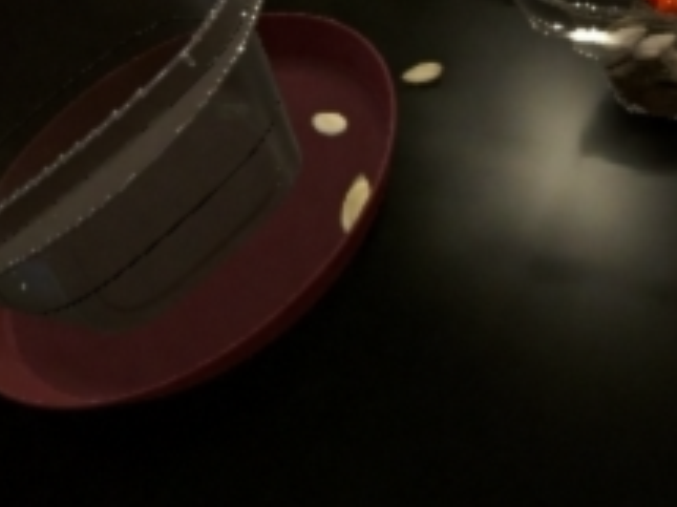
What's the range from the camera to pixel <341, 335>, in mm? Digits only.
=> 302
How far off is the round shallow tray near <196, 347> from whoever took this picture, in mm? Digits only.
=> 325
Using depth, how far is pixel <593, 495> from the round shallow tray near <196, 347>, in mm? Digits only.
=> 153
Who's farther from the camera here, pixel <253, 373> or pixel <401, 477>?
=> pixel <253, 373>
What's the as-the-crow-flies distance from pixel <341, 335> to pixel <401, 477>, in mm? Digits only.
=> 58
Does the camera see pixel <527, 303> from a shorter distance than pixel <593, 495>? (Y/N)
=> N
